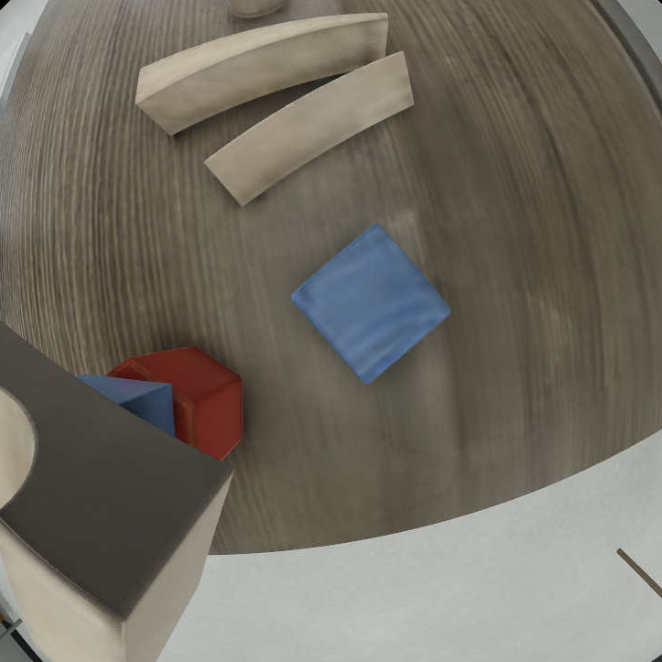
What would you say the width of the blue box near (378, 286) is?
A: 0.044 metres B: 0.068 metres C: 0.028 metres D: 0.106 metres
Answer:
C
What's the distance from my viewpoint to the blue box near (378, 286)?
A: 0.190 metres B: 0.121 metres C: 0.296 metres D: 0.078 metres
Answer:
D
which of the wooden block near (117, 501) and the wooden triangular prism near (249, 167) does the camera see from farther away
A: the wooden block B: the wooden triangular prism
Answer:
B
